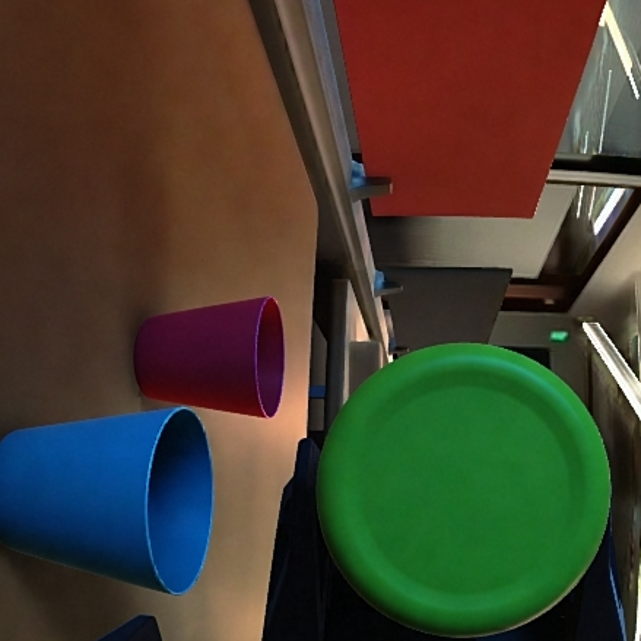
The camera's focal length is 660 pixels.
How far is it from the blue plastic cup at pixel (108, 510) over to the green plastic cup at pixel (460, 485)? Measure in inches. 6.3in.
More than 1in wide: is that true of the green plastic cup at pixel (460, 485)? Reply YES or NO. YES.
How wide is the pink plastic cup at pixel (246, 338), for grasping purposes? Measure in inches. 2.5in.
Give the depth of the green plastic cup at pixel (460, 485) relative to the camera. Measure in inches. 4.7in.
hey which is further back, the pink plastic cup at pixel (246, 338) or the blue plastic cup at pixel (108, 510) The pink plastic cup.
